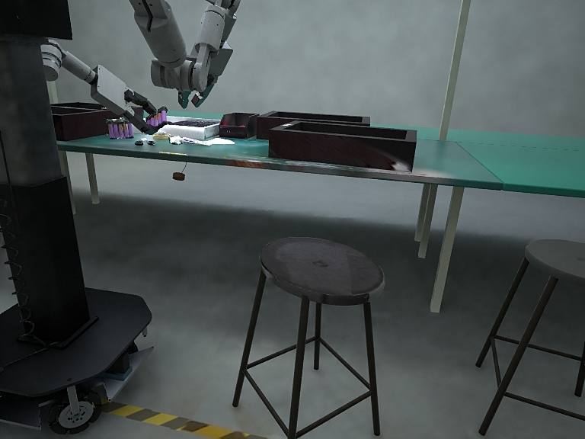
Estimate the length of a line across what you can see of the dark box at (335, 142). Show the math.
Actual size ≈ 57.2 cm
Endpoints: (268, 136), (415, 151)
Size in the image = √((415 - 268)² + (151 - 136)²) = 148 px
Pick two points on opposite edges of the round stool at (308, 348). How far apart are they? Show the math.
Actual size ≈ 55.0 cm
Endpoints: (306, 433), (312, 237)
Size in the image = √((312 - 306)² + (433 - 237)²) = 196 px
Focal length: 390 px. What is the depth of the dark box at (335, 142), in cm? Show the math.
Distance from the camera = focal length × actual size / size in the image = 390 × 57.2 / 148 = 150.7 cm
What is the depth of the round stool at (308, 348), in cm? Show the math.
Distance from the camera = focal length × actual size / size in the image = 390 × 55.0 / 196 = 109.4 cm
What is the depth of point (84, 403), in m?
1.212
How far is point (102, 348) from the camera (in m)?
1.240
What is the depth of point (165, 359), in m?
1.564
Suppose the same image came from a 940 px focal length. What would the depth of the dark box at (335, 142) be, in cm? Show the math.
Distance from the camera = focal length × actual size / size in the image = 940 × 57.2 / 148 = 363.3 cm
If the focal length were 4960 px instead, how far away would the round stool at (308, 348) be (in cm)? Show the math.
Distance from the camera = focal length × actual size / size in the image = 4960 × 55.0 / 196 = 1391.8 cm
